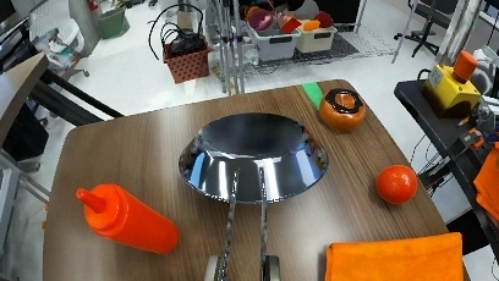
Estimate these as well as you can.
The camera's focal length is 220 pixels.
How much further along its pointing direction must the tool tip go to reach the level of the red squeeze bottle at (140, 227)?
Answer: 1.9 centimetres.
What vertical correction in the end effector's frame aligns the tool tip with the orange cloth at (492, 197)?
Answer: 5.0 centimetres down.
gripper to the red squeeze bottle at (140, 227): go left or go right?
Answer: Left.
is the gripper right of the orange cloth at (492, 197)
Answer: No.
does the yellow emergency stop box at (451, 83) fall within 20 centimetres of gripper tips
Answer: No.
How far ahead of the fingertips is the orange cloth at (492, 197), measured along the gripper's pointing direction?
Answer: 5.2 centimetres.
